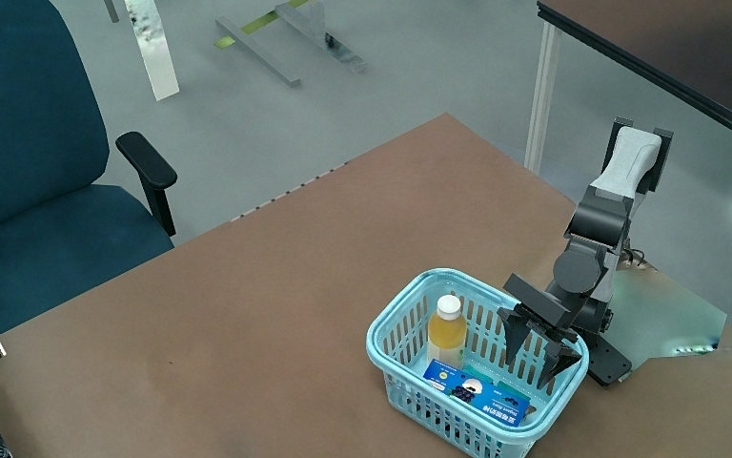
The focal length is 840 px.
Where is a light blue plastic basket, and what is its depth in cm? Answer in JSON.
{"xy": [516, 439], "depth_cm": 123.1}
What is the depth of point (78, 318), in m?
1.632
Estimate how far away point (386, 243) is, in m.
1.749
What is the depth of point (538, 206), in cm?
181.4
